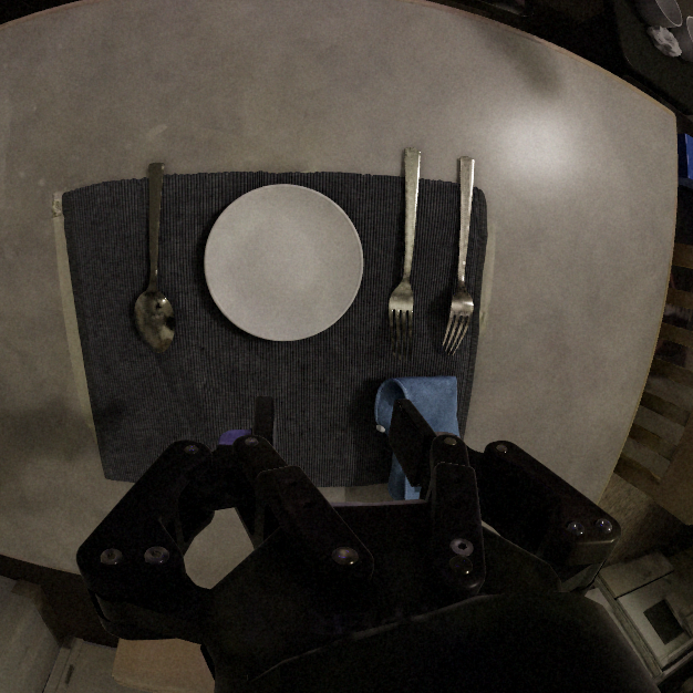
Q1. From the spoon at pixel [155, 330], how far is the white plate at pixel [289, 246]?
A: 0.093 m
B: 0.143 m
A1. B

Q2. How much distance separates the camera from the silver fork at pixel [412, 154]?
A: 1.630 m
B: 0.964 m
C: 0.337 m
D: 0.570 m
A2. C

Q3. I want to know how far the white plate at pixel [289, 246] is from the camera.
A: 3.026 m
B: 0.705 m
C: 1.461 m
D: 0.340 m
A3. D

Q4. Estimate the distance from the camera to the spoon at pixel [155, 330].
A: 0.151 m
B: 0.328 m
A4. B

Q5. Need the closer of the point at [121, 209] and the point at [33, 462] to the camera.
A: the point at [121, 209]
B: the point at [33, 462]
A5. A

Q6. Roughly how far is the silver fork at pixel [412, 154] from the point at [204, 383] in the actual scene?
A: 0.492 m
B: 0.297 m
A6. B

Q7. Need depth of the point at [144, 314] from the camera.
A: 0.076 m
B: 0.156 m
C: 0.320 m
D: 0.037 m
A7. C

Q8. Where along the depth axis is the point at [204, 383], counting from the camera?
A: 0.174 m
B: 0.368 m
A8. B

